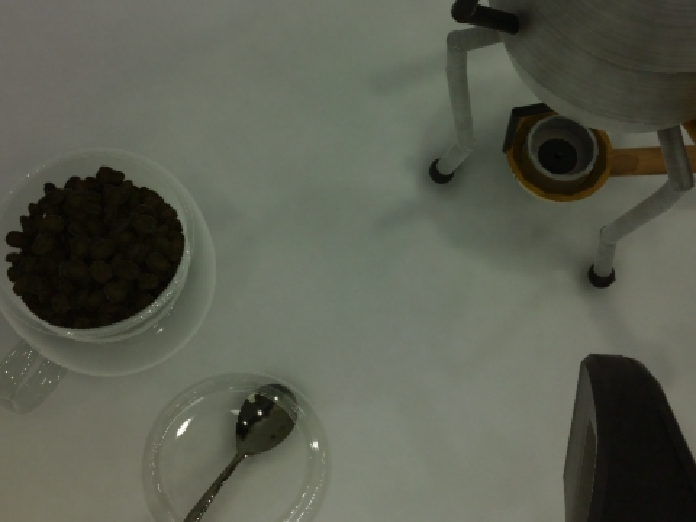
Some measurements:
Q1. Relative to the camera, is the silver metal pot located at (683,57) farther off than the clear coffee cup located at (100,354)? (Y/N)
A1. N

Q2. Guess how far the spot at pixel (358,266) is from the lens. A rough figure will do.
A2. 51 cm, roughly.

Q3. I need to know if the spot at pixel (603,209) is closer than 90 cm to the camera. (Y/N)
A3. Y

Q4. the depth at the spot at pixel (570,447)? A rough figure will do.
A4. Approximately 12 cm.

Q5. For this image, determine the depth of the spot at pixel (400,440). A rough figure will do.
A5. 48 cm from the camera.

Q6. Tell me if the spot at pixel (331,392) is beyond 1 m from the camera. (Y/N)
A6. N

